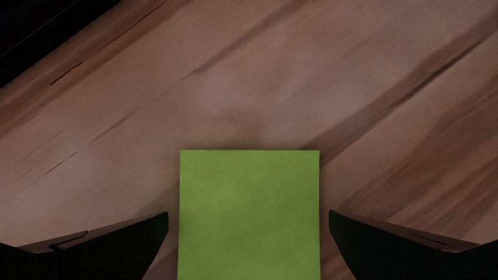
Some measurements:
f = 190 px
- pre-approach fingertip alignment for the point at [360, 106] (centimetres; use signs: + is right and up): 6.5, 6.2
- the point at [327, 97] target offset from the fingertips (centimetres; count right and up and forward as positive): 4.5, 6.7, 1.3
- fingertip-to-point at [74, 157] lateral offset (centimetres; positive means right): -9.6
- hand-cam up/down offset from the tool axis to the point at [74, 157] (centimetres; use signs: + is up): 3.3
